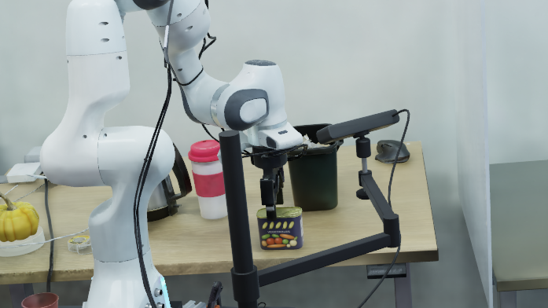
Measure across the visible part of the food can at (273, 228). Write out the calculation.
Physical size: about 9.7 cm
Edge pixels: (258, 229), (302, 227)
Size in pixels = sqrt((302 - 258)^2 + (229 - 227)^2) = 44 px
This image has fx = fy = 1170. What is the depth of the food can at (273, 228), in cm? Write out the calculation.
Depth = focal length * physical size / size in pixels = 1170 * 9.7 / 44 = 257.9 cm
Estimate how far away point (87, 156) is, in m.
2.146
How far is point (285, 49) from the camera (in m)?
3.255
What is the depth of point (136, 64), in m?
3.309
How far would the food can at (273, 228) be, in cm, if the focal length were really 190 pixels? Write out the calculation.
Depth = focal length * physical size / size in pixels = 190 * 9.7 / 44 = 41.9 cm
